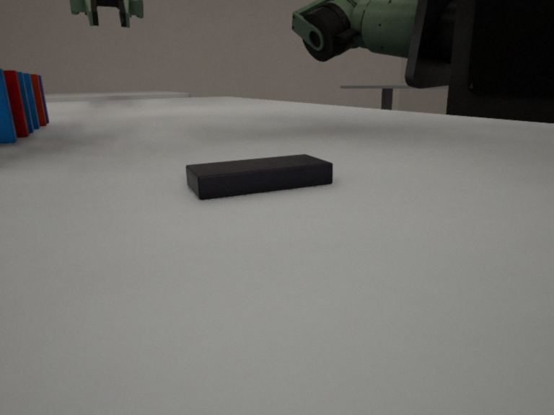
Give me the depth of the black domino at (304,166).

5.1 inches

Give me the depth of point (236,253).

3.2 inches

Give me the depth of point (487,104).

18.7 inches

Give me the depth of point (235,153).

7.9 inches

Give me the depth of point (436,215).

4.0 inches

Give me the depth of point (516,78).

17.0 inches

From where the camera sits, does point (419,219) lie nearer than point (477,6)? Write 1 for yes and 0 for no.

1

Between point (477,6) and the black domino at (304,166), how far is it?

17.9 inches

